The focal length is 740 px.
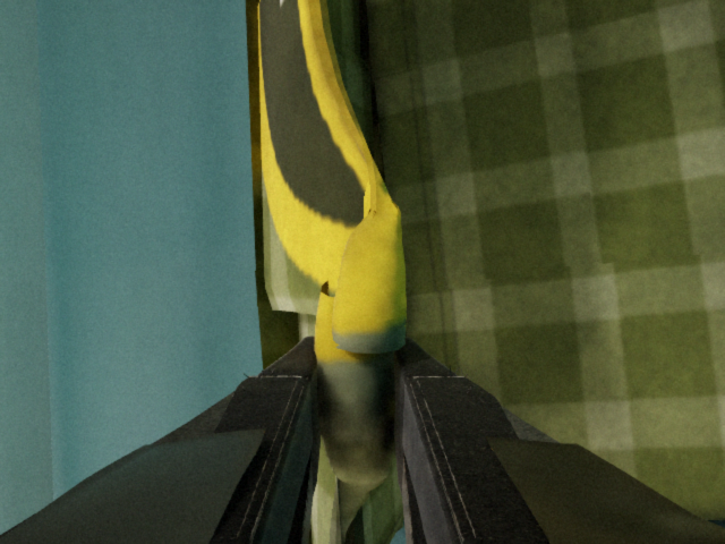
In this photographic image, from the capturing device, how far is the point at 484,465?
82 mm

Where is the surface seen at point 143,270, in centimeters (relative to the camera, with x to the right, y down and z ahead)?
(-9.5, -0.1, 32.2)

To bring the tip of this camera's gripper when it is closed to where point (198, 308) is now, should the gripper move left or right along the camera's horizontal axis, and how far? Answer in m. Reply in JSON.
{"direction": "left", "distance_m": 0.067}

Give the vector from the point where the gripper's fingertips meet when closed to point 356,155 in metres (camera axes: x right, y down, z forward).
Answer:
(0.000, -0.038, 0.002)

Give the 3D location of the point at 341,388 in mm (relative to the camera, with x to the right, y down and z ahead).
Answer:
(-3, 19, 120)

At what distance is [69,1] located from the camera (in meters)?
0.35

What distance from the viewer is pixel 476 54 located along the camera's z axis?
0.25m

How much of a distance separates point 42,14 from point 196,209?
0.439ft

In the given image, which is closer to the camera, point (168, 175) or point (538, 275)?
point (538, 275)

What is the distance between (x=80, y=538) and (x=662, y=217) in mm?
203

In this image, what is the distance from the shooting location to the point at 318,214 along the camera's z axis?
0.519ft

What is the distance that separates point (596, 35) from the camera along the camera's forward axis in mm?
237

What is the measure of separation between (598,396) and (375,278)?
0.14 metres

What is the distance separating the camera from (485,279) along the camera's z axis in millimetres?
249

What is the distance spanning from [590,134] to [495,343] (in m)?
0.07

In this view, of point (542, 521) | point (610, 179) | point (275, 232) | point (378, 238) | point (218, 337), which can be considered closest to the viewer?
point (542, 521)

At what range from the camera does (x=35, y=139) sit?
353 mm

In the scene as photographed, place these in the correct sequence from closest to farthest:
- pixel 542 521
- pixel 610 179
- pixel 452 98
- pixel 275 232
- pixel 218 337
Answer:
pixel 542 521
pixel 275 232
pixel 610 179
pixel 452 98
pixel 218 337

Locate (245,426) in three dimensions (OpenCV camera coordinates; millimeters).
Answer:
(-15, 19, 93)

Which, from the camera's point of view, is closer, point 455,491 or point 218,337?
point 455,491

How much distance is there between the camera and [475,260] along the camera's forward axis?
25.1cm

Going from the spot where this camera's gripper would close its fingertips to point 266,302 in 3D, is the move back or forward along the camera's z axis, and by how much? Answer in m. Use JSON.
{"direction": "forward", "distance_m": 0.061}

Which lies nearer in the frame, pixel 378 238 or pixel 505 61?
pixel 378 238

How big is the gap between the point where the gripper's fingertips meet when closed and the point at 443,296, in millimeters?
120

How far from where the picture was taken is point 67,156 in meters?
0.34

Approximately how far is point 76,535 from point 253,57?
16.0 centimetres

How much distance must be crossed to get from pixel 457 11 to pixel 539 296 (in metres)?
0.10
